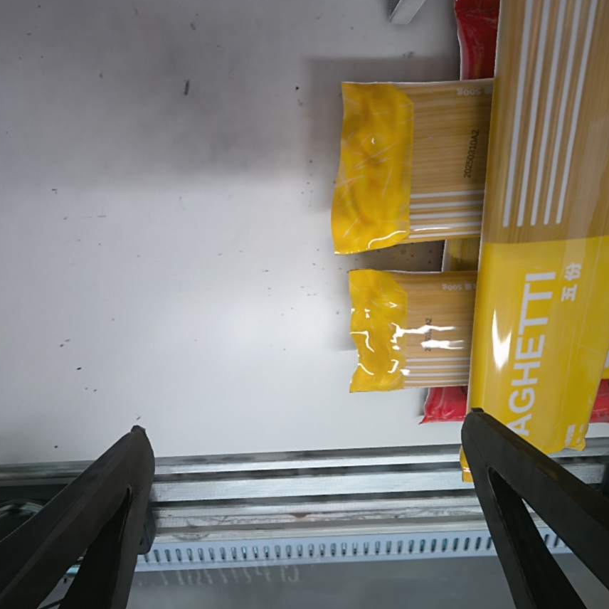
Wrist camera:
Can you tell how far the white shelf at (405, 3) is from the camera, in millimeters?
164
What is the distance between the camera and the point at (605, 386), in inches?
9.9
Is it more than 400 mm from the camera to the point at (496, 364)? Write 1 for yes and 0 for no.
0
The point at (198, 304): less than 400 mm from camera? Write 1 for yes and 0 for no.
1
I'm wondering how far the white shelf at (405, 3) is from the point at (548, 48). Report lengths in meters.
0.077
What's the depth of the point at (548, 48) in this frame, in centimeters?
13.1
